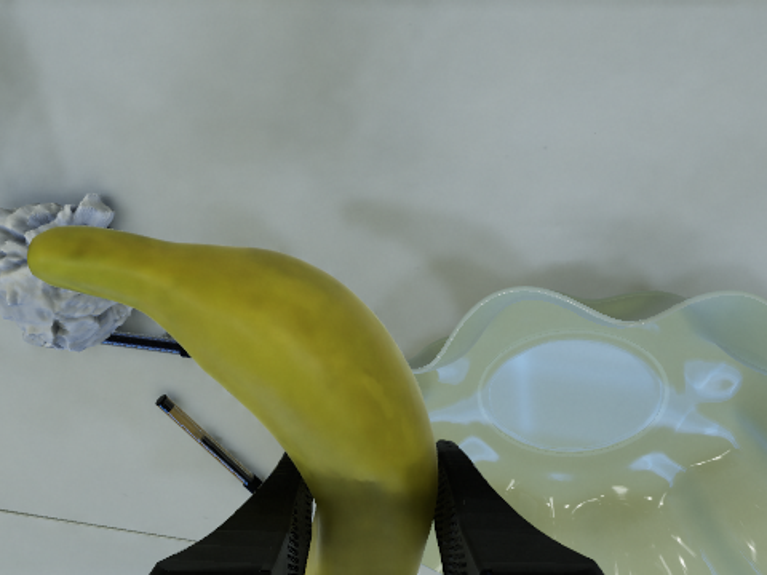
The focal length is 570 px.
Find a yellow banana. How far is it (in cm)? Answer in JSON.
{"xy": [325, 348], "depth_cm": 11.4}
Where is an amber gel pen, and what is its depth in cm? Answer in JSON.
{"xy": [202, 440], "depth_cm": 34.6}
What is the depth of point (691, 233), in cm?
22.4
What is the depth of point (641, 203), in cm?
22.0
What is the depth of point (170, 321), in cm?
11.8
